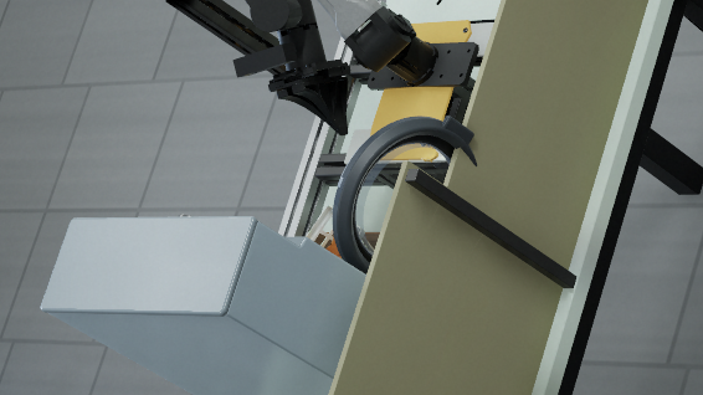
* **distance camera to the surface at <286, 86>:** 14.0 ft
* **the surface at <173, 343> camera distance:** 14.1 ft
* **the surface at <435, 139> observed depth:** 14.2 ft
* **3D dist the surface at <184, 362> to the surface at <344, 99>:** 1.4 ft
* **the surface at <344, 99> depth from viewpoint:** 14.2 ft
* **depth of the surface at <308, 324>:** 13.7 ft
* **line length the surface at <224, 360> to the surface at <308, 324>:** 0.6 ft
